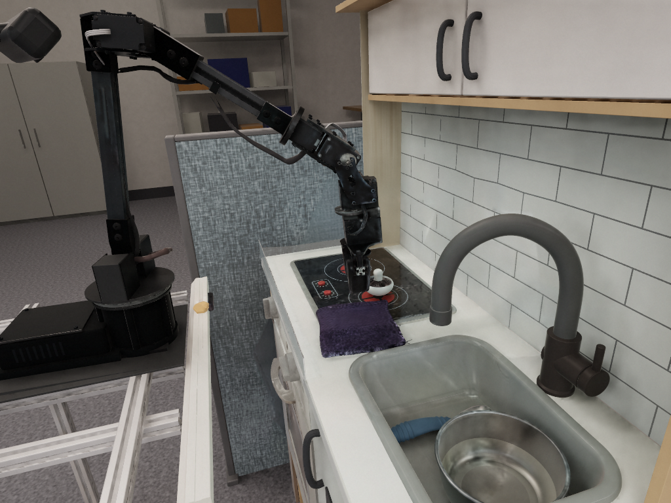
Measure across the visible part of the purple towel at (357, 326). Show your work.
Actual size ≈ 10.2 cm
Edge pixels: (319, 332), (395, 322)
Size in the image = √((395 − 319)² + (332 − 322)²) = 77 px
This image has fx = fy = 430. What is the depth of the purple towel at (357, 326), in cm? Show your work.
Depth = focal length × actual size / size in the image = 430 × 10.2 / 77 = 57.0 cm
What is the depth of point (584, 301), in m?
0.436
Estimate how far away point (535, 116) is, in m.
0.463
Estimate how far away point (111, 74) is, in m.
0.455
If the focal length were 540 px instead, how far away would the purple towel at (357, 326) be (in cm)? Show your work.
Depth = focal length × actual size / size in the image = 540 × 10.2 / 77 = 71.5 cm
